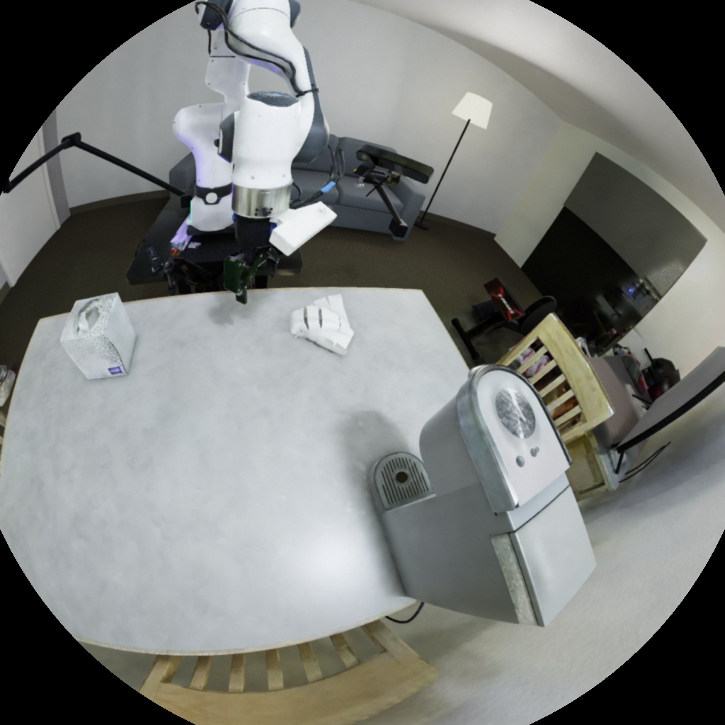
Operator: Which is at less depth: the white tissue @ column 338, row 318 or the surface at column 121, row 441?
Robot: The surface at column 121, row 441
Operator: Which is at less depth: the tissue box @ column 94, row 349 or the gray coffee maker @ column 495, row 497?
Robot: The gray coffee maker
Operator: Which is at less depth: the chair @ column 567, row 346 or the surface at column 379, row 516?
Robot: The surface at column 379, row 516
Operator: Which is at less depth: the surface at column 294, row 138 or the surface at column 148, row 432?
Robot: The surface at column 294, row 138
